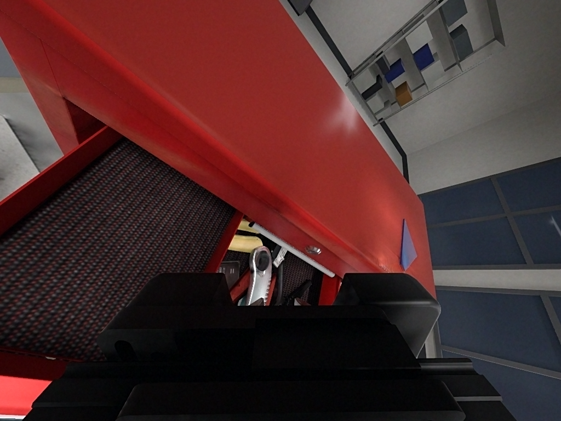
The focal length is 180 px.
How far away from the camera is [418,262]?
33.1 cm

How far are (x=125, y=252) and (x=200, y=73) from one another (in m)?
0.17

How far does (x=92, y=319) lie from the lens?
5.82 inches

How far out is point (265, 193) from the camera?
0.546 feet

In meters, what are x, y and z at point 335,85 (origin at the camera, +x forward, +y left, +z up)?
(0.293, -0.088, 0.201)

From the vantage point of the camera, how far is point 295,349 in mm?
33

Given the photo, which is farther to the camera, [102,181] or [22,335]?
[102,181]

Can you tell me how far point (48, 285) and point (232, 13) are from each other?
0.28 meters

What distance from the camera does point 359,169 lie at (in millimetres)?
272

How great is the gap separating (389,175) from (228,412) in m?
0.40

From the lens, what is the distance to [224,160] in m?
0.15

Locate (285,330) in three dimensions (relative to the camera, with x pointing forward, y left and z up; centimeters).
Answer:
(3.6, -0.1, -2.4)

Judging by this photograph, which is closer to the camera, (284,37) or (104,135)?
(104,135)

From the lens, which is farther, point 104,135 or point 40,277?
point 104,135

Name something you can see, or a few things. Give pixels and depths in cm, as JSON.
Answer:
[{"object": "flat blue-purple wedge", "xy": [406, 250], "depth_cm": 30.1}]

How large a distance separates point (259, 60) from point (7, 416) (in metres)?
0.30

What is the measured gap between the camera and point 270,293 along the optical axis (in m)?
0.28

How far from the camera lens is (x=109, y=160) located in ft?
0.59
